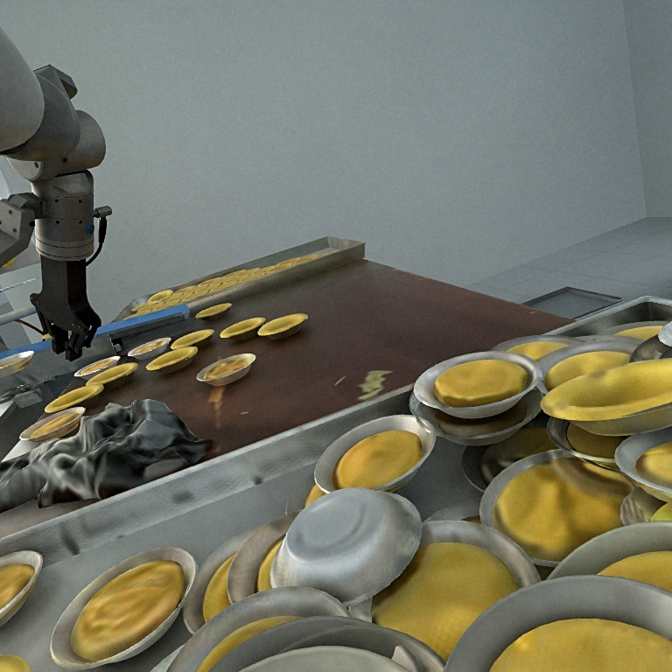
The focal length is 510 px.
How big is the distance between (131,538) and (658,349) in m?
0.36

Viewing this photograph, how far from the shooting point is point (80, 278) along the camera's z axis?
1.894 ft

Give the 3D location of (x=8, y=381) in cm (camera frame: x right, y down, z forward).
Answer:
(-56.6, 7.8, 87.6)

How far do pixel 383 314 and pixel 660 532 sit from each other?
1.758 ft

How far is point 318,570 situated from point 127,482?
259mm

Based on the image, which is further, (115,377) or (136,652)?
(115,377)

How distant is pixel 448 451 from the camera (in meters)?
0.33

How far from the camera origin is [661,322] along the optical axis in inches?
15.04

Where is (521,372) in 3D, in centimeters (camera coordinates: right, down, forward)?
(10.9, 2.1, 29.9)

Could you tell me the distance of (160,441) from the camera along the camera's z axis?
0.44 meters

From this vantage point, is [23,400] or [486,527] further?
[23,400]

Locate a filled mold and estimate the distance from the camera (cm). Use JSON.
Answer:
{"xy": [21, 360], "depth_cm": 66.3}

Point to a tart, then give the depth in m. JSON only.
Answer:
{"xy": [147, 593], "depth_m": 0.262}

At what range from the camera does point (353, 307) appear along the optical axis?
77.3cm

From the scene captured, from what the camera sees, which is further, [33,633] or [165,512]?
[165,512]

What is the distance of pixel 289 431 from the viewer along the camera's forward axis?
1.197 ft

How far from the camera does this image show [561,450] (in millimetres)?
254

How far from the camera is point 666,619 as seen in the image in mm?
132

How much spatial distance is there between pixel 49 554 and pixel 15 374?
648 mm
